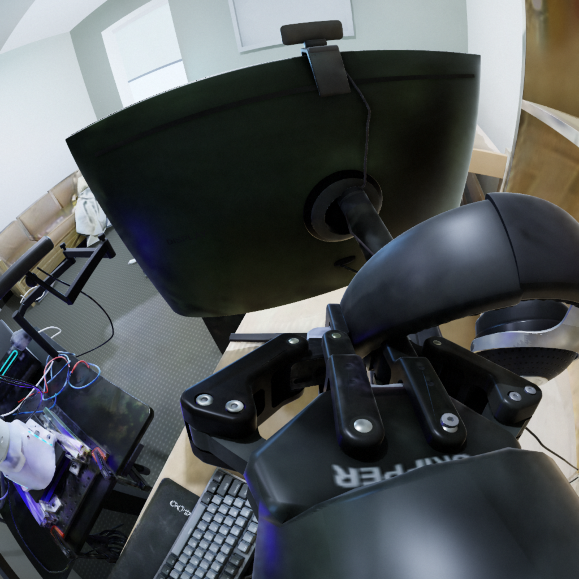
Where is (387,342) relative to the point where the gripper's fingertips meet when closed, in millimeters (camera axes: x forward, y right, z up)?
(-51, 7, -5)

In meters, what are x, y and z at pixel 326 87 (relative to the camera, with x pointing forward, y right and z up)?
(0.299, 0.046, 0.248)

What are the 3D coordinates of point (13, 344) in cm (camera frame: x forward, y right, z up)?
(60.6, -85.6, -17.1)

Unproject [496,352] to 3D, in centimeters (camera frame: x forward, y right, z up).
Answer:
(17.3, 15.1, -4.6)

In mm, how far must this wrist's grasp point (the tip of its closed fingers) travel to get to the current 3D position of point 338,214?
274

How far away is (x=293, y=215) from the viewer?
1.296 ft

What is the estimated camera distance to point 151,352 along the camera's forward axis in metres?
1.642

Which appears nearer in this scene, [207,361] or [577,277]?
[577,277]

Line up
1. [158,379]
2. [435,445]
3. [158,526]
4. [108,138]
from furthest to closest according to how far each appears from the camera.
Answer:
1. [158,379]
2. [158,526]
3. [108,138]
4. [435,445]

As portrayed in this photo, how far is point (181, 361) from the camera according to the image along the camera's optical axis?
5.159 ft

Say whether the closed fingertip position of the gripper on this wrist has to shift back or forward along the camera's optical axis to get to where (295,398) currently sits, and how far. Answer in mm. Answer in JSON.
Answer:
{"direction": "back", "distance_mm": 49}

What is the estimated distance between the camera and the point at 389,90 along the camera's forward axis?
314 millimetres

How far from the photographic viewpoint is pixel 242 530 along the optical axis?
1.161 feet

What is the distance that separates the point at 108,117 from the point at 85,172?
0.294 ft

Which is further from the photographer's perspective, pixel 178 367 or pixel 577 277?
pixel 178 367

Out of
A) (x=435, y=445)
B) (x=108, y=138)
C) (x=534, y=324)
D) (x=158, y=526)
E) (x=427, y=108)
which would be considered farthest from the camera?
(x=158, y=526)

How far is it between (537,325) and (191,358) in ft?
5.402

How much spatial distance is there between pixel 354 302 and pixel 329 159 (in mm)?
277

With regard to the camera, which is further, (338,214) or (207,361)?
(207,361)

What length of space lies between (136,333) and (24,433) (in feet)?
4.708

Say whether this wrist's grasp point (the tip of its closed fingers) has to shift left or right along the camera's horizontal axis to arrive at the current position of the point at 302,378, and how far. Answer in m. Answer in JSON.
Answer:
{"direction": "left", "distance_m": 0.029}

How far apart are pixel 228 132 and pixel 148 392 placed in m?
1.546

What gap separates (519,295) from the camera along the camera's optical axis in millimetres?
75

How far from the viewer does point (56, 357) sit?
716 mm

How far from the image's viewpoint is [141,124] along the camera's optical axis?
294mm

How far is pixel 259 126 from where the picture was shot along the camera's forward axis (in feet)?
1.027

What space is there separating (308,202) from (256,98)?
15.4 cm
